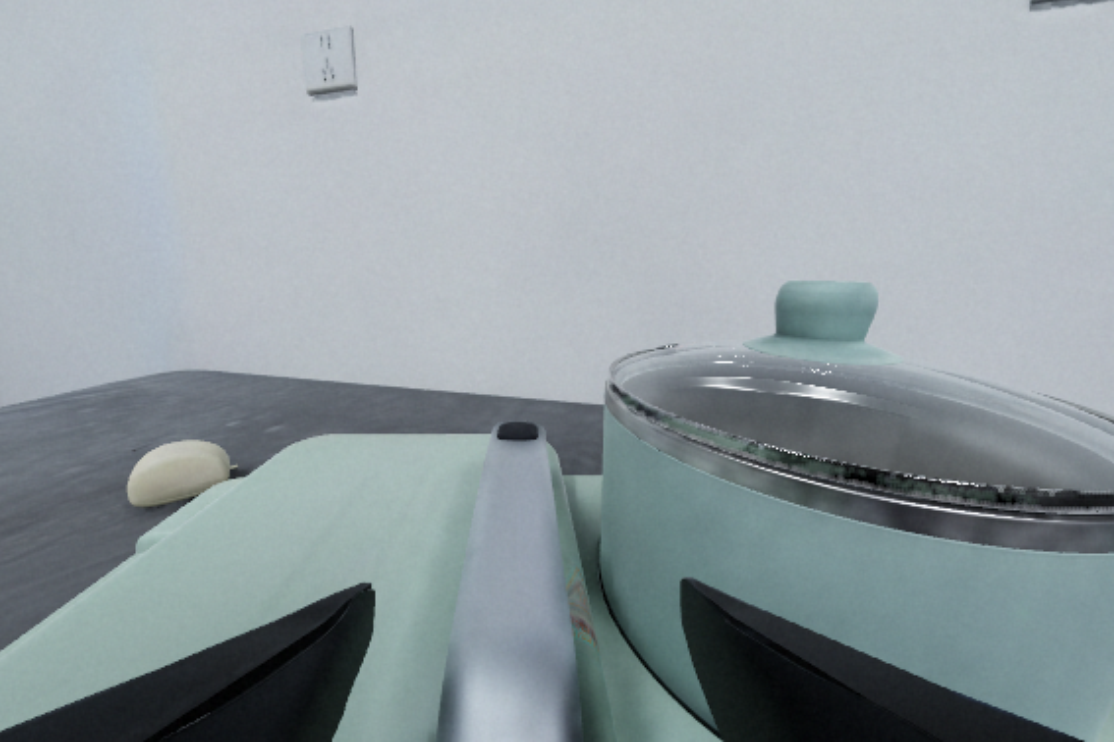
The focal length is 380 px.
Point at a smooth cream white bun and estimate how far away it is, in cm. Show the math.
Location: (197, 464)
Endpoints: (172, 443), (187, 498)
Apparent span = √((187 − 172)² + (498 − 443)²) = 57 px
Physical span ≈ 4.7 cm
Distance = focal length × physical span ÷ apparent span = 380 × 4.7 ÷ 57 = 31.3 cm
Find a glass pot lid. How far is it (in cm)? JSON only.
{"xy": [763, 383], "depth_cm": 12.0}
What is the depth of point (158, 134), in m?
0.67
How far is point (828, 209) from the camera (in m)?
0.46
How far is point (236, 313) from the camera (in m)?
0.70
